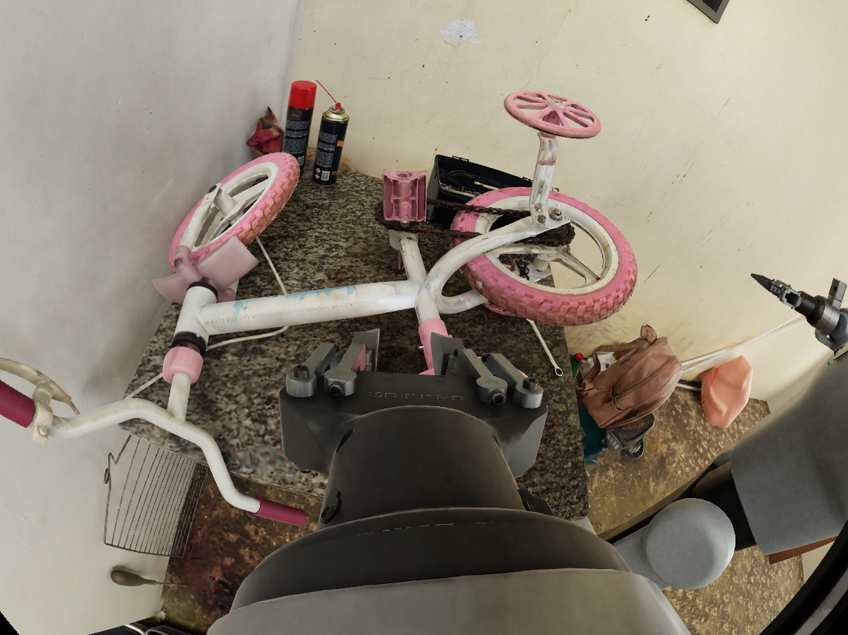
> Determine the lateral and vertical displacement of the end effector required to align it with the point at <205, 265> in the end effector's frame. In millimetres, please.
253 to the left / 28 up
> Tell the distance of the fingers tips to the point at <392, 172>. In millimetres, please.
207
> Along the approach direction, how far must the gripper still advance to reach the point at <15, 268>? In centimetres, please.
1.7
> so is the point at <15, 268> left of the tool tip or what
Yep
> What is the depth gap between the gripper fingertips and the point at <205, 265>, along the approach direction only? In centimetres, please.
20.6
